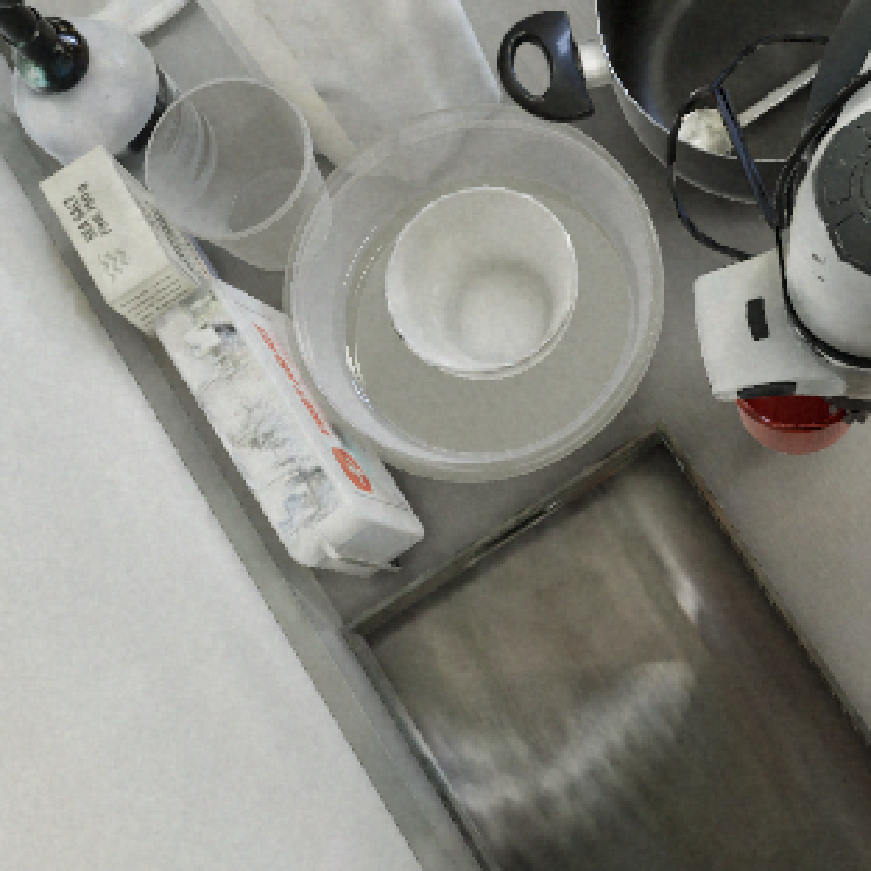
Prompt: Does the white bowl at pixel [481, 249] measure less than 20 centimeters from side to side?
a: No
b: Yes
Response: b: Yes

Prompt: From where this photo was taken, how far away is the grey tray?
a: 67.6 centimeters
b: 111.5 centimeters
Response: b: 111.5 centimeters

